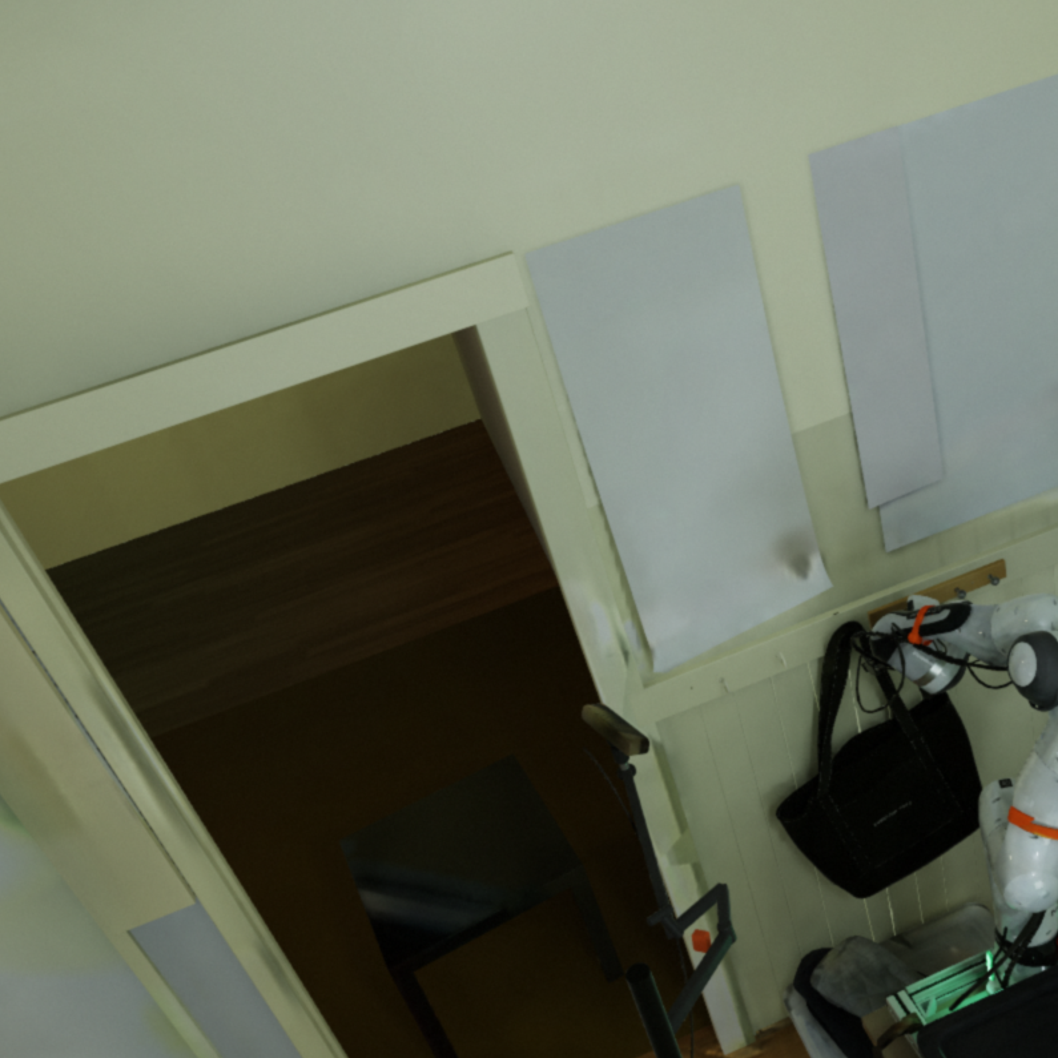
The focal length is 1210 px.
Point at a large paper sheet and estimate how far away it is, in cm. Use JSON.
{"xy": [631, 318], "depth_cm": 206.7}
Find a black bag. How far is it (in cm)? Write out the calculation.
Location: (898, 769)
Edges: (777, 816), (951, 700)
Apparent span = √((951 − 777)² + (816 − 700)²) = 209 px
Physical span ≈ 45.8 cm
Depth = focal length × physical span / apparent span = 1210 × 45.8 / 209 = 265.2 cm
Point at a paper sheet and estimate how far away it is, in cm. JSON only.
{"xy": [993, 160], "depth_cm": 214.7}
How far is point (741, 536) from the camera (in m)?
2.305
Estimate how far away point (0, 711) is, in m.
2.027
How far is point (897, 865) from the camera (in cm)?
274.5
